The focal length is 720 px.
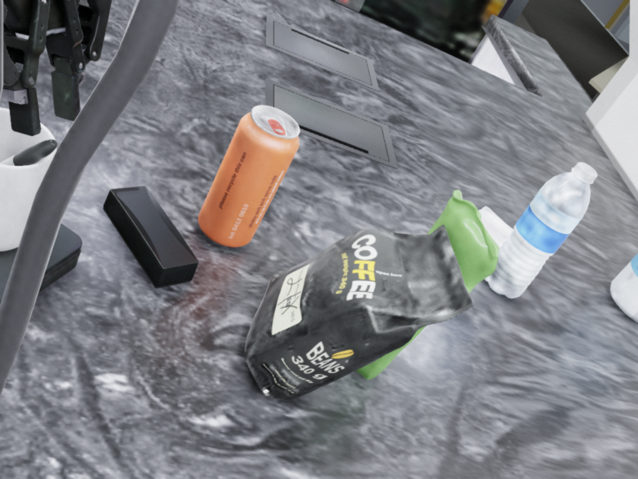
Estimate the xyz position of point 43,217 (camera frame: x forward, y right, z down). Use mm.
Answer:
(107, -41, -3)

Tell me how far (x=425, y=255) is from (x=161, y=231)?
0.269 m

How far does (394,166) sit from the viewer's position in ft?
3.702

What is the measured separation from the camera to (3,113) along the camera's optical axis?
616mm

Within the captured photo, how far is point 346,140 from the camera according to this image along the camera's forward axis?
112.4 cm

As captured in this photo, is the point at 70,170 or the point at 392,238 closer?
the point at 70,170

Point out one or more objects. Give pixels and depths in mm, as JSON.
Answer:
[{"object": "clear plastic bottle", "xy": [543, 226], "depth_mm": 915}, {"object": "black coffee bag", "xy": [344, 317], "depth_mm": 619}, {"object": "orange can", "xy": [224, 209], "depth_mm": 769}, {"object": "small black box", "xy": [131, 217], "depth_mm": 730}]

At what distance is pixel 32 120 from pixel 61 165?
0.481 m

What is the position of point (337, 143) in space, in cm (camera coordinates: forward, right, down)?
(110.5, 2.8, -14.8)

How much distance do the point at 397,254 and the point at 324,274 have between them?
0.073 m

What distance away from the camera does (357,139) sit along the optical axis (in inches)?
45.07

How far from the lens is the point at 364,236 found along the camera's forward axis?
0.690 meters

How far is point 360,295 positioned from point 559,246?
41.8 cm

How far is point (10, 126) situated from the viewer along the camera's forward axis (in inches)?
24.60

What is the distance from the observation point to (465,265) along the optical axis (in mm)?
676

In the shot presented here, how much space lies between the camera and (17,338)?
4.77 inches

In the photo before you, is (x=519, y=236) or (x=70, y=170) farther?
(x=519, y=236)

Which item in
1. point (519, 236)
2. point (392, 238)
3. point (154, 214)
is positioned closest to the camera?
point (392, 238)
